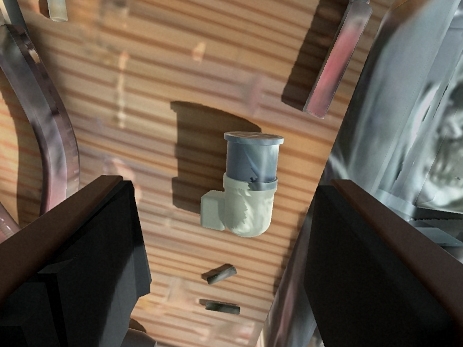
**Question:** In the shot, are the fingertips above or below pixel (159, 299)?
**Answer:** Above.

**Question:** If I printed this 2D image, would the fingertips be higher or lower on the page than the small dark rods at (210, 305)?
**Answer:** Higher.

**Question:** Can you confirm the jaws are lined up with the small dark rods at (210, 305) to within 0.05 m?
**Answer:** No.

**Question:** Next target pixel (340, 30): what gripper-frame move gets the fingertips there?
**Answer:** 0.044 m right, 0.047 m up, 0.072 m forward.

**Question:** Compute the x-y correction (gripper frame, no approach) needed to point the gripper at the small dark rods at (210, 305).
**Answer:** 0.010 m left, 0.078 m down.

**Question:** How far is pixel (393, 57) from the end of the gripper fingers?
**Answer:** 0.084 m.

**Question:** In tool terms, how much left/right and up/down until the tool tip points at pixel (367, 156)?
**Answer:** 0.045 m right, 0.007 m up.

